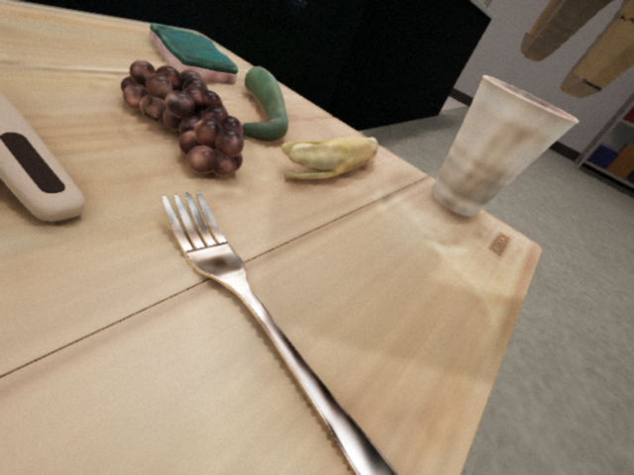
Give me the direct distance from the yellow banana seen at (353,154) to the metal utensil seen at (363,458). [m] Round it. Answer in a sentence. The 3D distance between the yellow banana seen at (353,154) and the metal utensil seen at (363,458) comes to 0.25 m.
What margin of depth does the point at (209,60) have over the yellow banana seen at (353,154) in m? Round it. Answer in a sentence. With the yellow banana seen at (353,154) set to zero depth, the point at (209,60) sits at 0.08 m.
I'm wondering how far the green curved vegetable seen at (261,84) is from the white cup seen at (527,132). [m] Round it. Answer in a sentence. Going straight from the white cup seen at (527,132) to the green curved vegetable seen at (261,84) covers 0.27 m.
